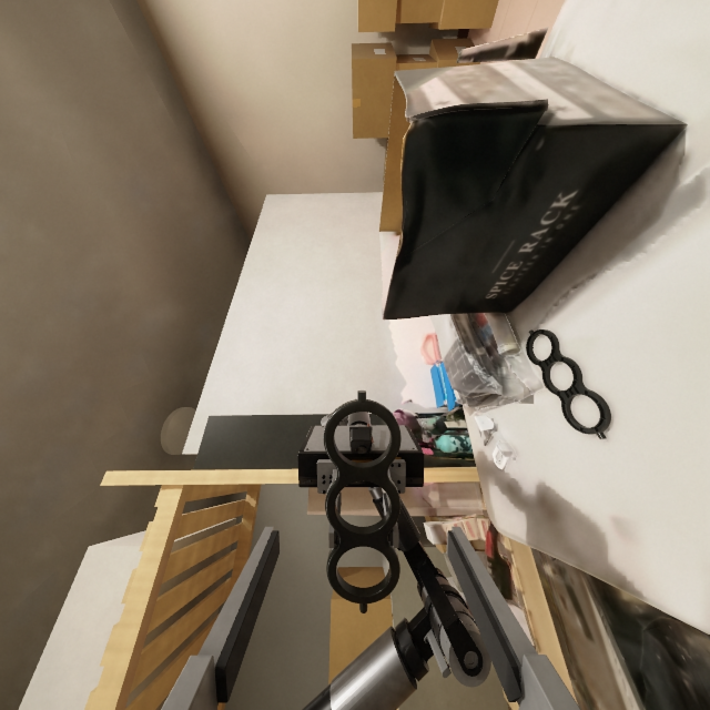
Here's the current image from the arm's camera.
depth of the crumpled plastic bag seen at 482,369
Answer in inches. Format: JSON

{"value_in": 16.9}

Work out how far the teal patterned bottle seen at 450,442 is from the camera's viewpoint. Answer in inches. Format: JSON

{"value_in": 32.9}

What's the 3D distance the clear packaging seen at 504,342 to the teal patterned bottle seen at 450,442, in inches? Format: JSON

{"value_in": 21.6}

